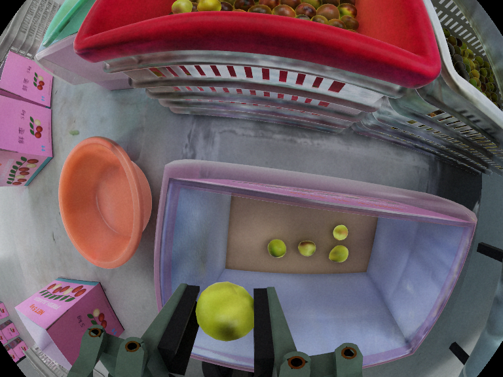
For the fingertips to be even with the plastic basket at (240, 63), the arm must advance 9 centimeters.
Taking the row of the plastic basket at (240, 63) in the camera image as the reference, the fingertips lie below it.
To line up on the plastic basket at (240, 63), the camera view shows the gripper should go up.
